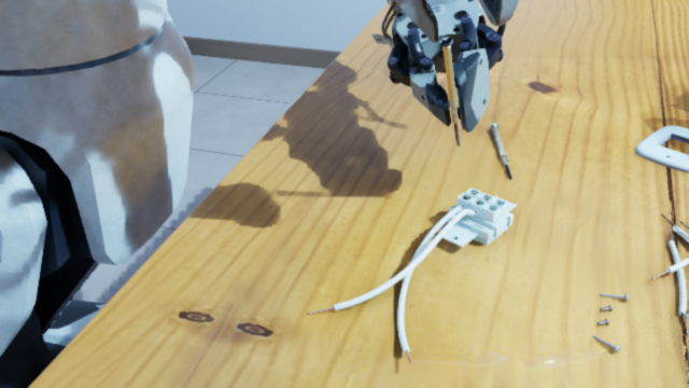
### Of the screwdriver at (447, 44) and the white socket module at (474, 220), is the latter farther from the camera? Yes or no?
Yes.

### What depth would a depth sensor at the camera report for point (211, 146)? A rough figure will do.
The estimated depth of point (211, 146) from the camera is 235 cm.

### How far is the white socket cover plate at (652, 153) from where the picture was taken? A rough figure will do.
From the lens, the white socket cover plate at (652, 153) is about 64 cm away.

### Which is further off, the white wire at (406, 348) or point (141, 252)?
Of the white wire at (406, 348) and point (141, 252), the one with the larger depth is point (141, 252).

